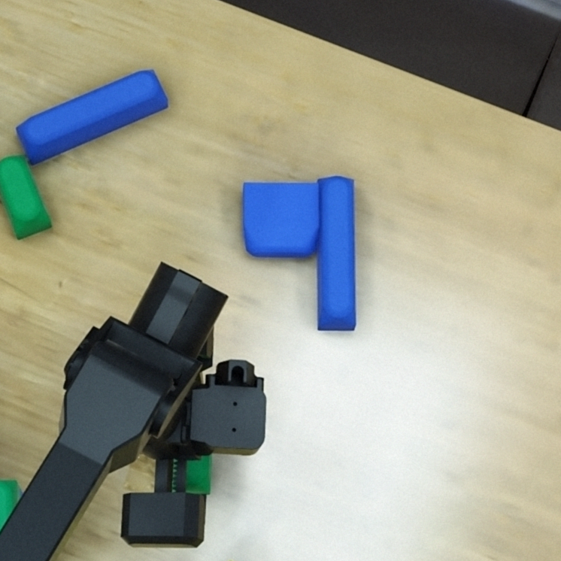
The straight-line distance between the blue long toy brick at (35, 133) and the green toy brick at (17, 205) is 0.06 metres.
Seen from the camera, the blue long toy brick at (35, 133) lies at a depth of 1.84 metres.
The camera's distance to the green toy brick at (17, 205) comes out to 1.83 metres.
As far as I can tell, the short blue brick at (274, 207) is 1.84 metres from the camera.
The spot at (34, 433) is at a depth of 1.82 metres.
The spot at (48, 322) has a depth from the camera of 1.84 metres.
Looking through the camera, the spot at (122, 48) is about 1.91 metres away.
